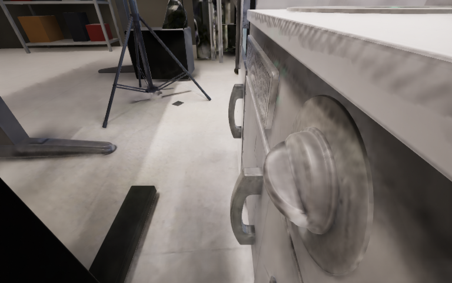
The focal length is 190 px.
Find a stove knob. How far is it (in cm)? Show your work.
Location: (295, 168)
Endpoints: (288, 136), (320, 234)
Size in the image = sqrt((320 - 288)^2 + (234 - 136)^2) = 103 px
Actual size: about 3.4 cm
Distance = focal length * actual size / size in the image = 190 * 3.4 / 103 = 6.3 cm
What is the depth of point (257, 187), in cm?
18.3
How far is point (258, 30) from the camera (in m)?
0.210
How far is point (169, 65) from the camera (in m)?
1.389
